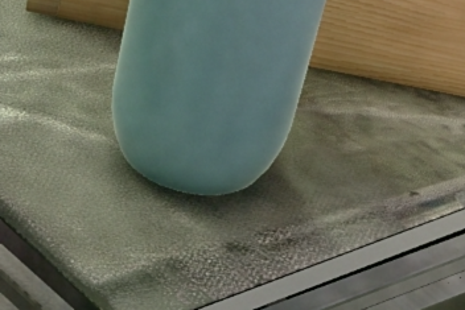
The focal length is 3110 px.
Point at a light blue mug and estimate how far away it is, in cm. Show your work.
Location: (189, 81)
Opposite edges: (128, 12), (310, 58)
Span in the image = √((310 − 128)² + (58 − 12)²) = 188 px
Real span ≈ 7.2 cm
Depth = focal length × real span / span in the image = 3110 × 7.2 / 188 = 119.1 cm
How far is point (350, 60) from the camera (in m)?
1.32
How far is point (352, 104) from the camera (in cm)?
130.3
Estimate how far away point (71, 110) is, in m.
1.25
